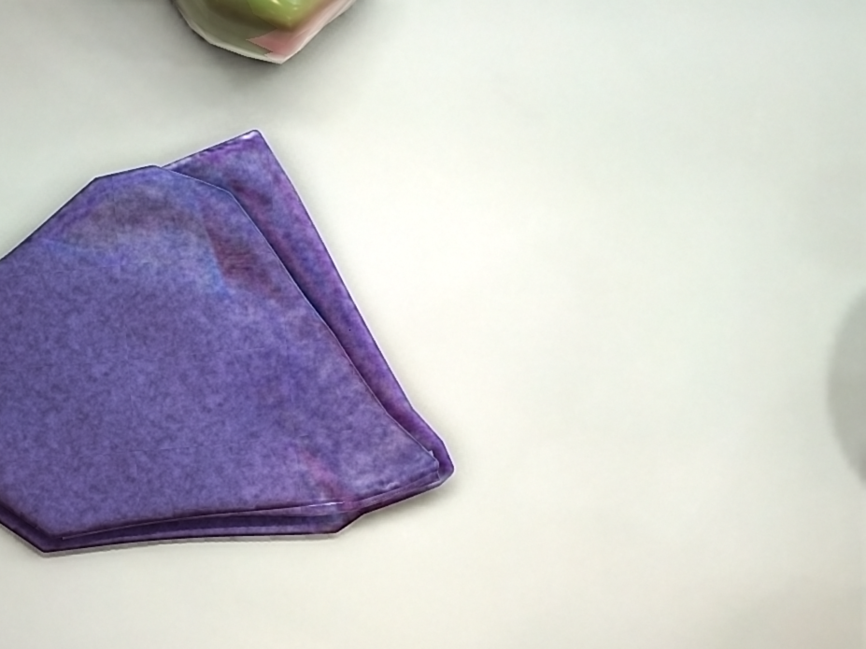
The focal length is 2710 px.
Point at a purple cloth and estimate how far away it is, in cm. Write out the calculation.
Pixel: (50, 393)
Endpoints: (43, 223), (226, 536)
Apparent size = sqrt((226 - 43)**2 + (536 - 223)**2) = 363 px
True size ~ 11.7 cm
Distance from the camera = focal length * true size / apparent size = 2710 * 11.7 / 363 = 87.3 cm
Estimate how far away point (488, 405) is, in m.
0.887
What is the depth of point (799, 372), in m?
0.894
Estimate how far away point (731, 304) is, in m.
0.899
